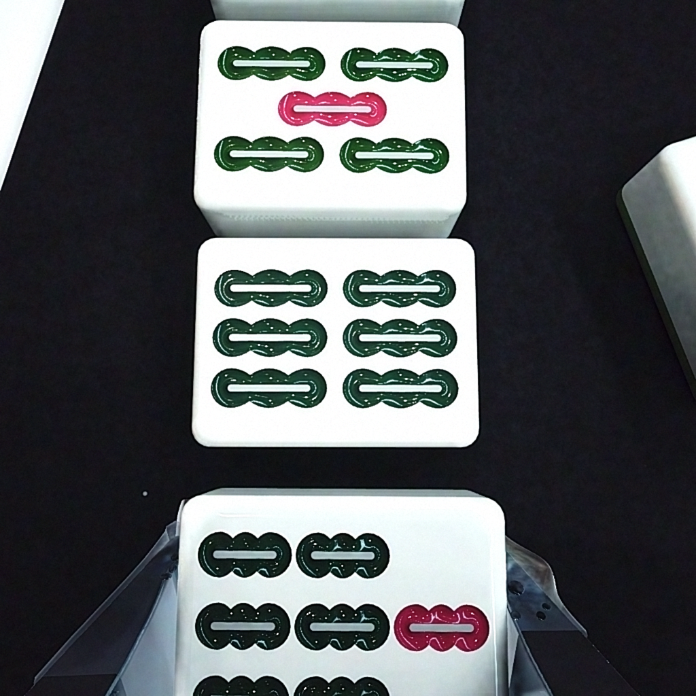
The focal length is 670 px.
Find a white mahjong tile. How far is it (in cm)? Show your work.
Location: (327, 372)
Edges: (194, 342), (476, 342)
Size in pixels = 476 - 194 = 282 px
Actual size ~ 4.3 cm
Depth = focal length * actual size / size in pixels = 670 * 4.3 / 282 = 10.2 cm
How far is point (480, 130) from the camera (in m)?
0.132
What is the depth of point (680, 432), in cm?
12.3
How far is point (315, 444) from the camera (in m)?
0.102
